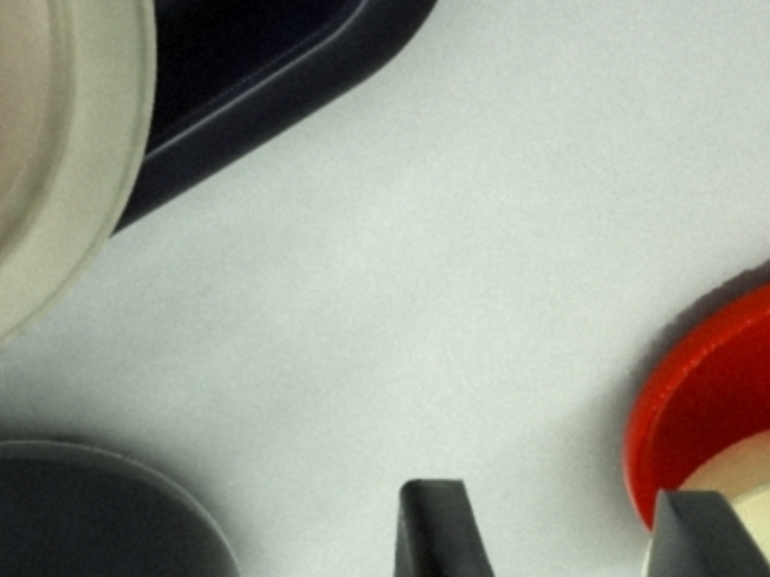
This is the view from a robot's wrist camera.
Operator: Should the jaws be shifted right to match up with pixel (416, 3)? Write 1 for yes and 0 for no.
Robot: 0
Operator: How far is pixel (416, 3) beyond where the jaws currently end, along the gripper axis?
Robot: The along-axis distance from the fingertips to pixel (416, 3) works out to 0.092 m.
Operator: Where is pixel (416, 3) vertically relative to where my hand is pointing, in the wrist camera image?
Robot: The up/down offset of pixel (416, 3) from the tool axis, in the gripper's frame, is 0.054 m up.
